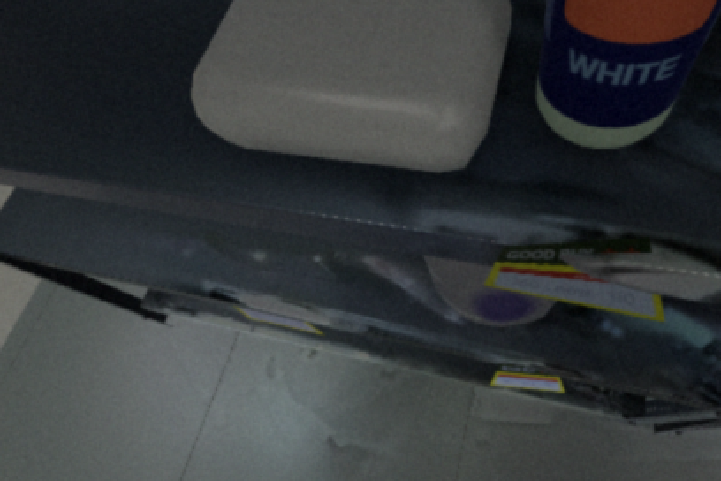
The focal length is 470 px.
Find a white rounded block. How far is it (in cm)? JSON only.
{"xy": [423, 30], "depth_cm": 22.1}
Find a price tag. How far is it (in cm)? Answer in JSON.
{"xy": [513, 271], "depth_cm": 24.6}
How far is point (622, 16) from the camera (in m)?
0.167
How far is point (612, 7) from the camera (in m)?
0.166
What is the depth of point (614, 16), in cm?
16.9
